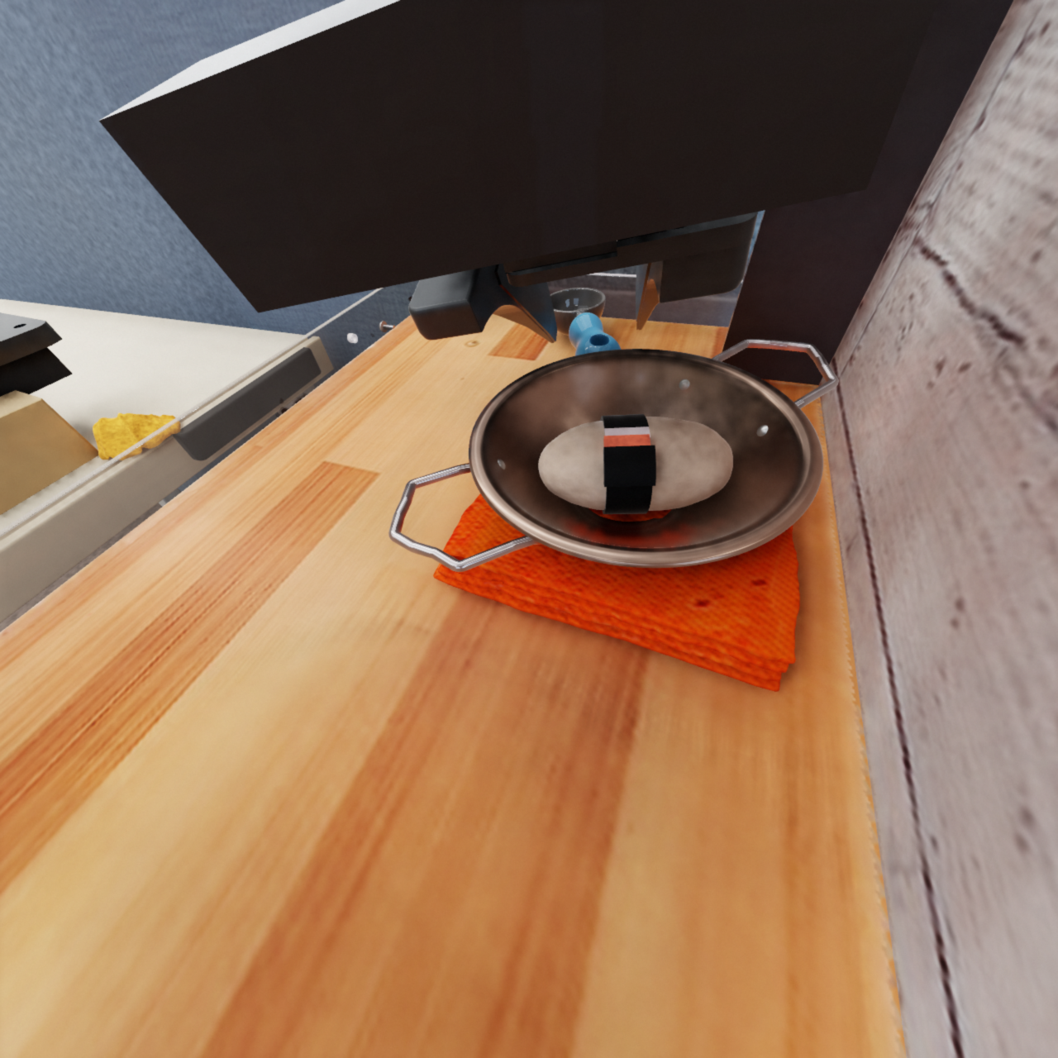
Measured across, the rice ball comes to 32 millimetres.
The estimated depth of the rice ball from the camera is 116 millimetres.
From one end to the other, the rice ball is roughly 59 millimetres.
